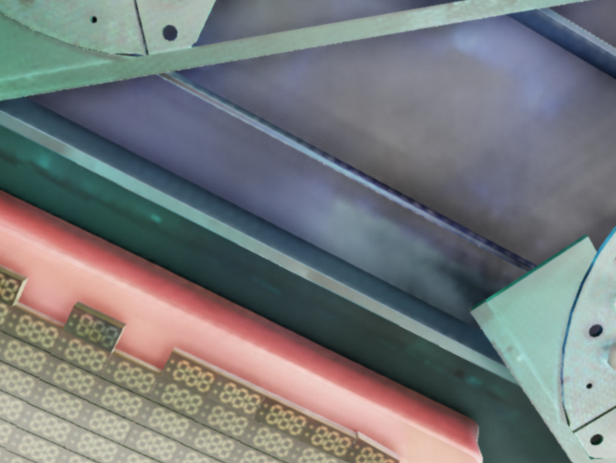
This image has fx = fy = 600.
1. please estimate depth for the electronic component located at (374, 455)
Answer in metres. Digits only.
0.223
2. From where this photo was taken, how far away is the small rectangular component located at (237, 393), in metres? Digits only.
0.217
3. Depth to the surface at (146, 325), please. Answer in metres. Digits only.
0.215
